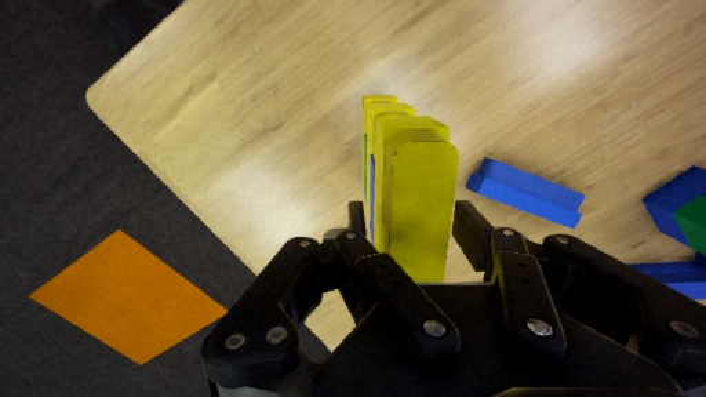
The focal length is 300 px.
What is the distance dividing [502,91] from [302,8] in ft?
0.710

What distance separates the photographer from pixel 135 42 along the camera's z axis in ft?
3.202

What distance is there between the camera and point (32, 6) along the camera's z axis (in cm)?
93.1

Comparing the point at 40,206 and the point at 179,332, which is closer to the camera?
the point at 40,206

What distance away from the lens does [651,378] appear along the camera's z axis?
0.221 ft

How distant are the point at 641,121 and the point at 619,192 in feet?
0.274

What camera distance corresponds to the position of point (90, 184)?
45.61 inches

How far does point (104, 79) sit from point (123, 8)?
915mm

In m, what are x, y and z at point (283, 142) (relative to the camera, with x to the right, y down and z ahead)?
(-0.076, -0.061, 0.333)

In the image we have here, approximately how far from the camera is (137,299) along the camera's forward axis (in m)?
1.376

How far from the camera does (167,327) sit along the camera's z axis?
56.82 inches

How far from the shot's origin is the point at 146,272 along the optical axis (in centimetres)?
131.8

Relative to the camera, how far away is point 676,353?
0.075 meters

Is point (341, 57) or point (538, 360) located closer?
point (538, 360)

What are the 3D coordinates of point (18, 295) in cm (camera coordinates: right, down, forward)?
(-149.1, 43.3, 135.3)

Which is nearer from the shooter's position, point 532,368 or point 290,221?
point 532,368

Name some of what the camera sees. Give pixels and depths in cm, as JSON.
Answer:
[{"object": "long blue block", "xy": [505, 185], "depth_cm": 32.5}, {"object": "yellow block", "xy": [421, 237], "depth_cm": 14.1}]

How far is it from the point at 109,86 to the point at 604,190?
1.840 ft
